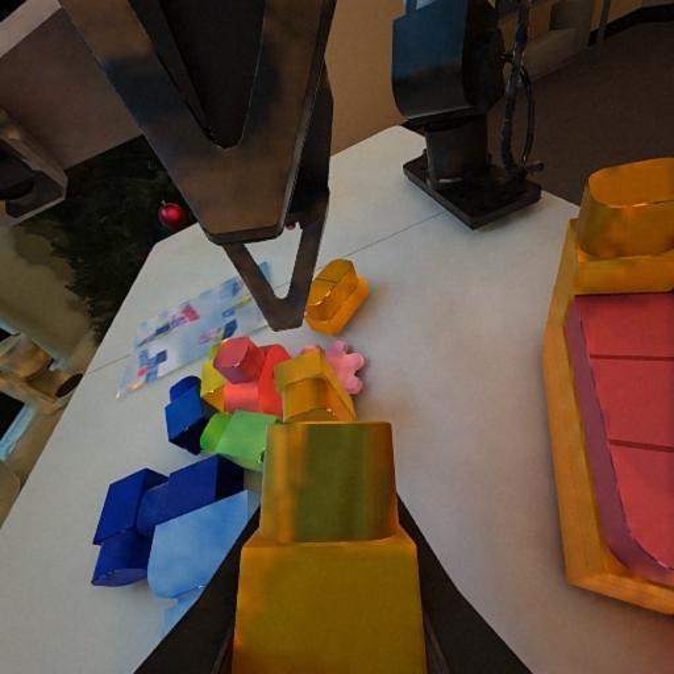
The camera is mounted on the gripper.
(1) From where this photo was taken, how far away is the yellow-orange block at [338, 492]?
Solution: about 5.5 centimetres
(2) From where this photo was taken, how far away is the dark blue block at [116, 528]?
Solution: about 18.5 centimetres
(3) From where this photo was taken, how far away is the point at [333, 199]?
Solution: about 47.7 centimetres
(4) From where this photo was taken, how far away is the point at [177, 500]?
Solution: about 18.3 centimetres
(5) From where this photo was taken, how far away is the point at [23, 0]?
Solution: about 11.2 centimetres
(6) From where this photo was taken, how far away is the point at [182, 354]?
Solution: about 33.8 centimetres
